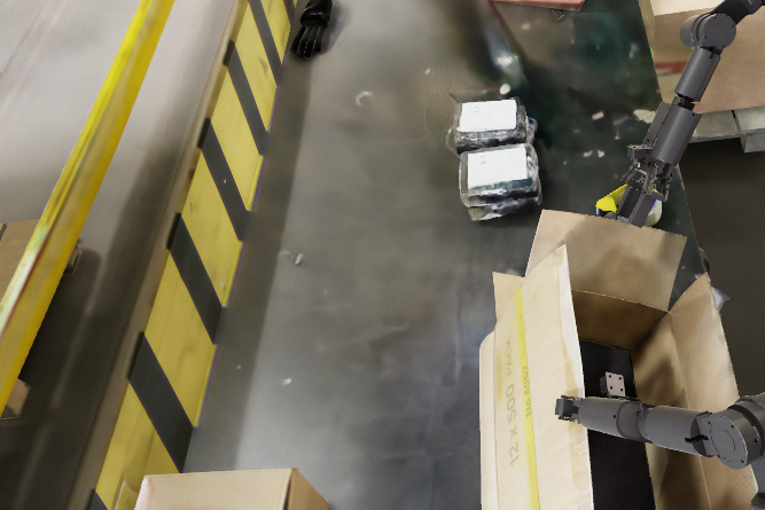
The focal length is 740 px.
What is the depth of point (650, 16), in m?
2.452
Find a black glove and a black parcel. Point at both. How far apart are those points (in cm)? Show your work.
Black glove: at (313, 21), depth: about 244.8 cm
Black parcel: at (512, 175), depth: about 175.6 cm
Gap across the image: about 78.5 cm
Depth gap = 244.8 - 175.6 = 69.2 cm
Distance = sqrt(gap across the image^2 + depth gap^2) = sqrt(78.5^2 + 69.2^2) = 104.6 cm
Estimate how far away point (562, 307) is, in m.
1.168
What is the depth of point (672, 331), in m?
1.342
